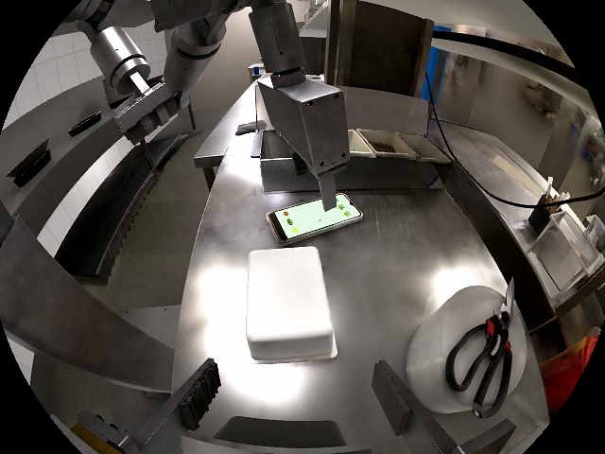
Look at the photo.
check: width of the white rectangular container near (298, 280) < 0.21 meters? Format: JSON
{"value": true}
Please report the distance between the lens and the off-white rectangular container near (413, 140). Give it in m. Format: JSON
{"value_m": 0.515}
the clear plastic box near (545, 258) vs the white rectangular container near (298, 280), which is further away
Format: JSON
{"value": "clear plastic box"}
